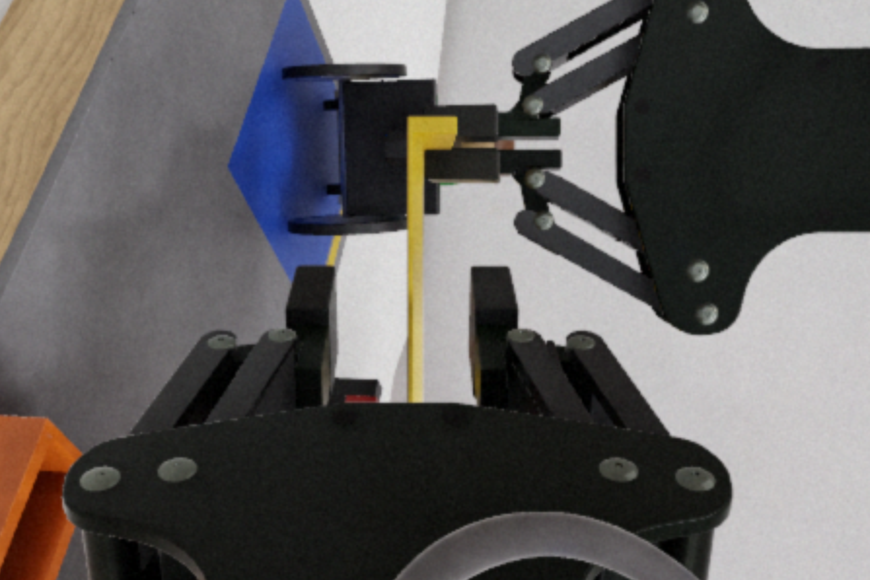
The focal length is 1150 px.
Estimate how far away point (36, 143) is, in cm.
30.0
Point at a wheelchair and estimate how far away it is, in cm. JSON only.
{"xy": [374, 106], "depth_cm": 41.0}
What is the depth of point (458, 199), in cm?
75.8
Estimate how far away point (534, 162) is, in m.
0.276
